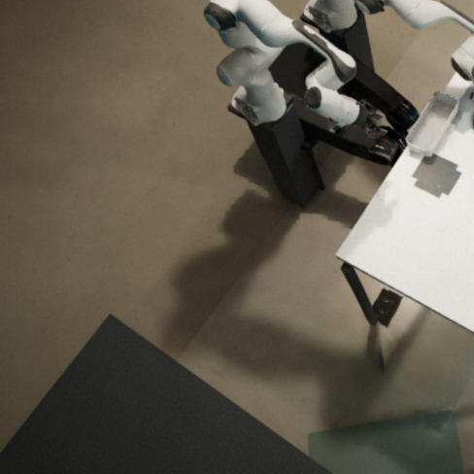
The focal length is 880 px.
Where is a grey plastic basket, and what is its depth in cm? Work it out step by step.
Position in the image: (441, 119)
Endpoints: (415, 151), (450, 95)
Size in the image = sqrt((450 - 415)^2 + (151 - 95)^2) = 66 px
Physical size: about 25.3 cm
Distance = focal length * physical size / size in the image = 880 * 25.3 / 66 = 337.3 cm
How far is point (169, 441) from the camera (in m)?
3.636
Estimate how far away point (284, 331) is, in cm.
378.1
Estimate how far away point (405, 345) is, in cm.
366.5
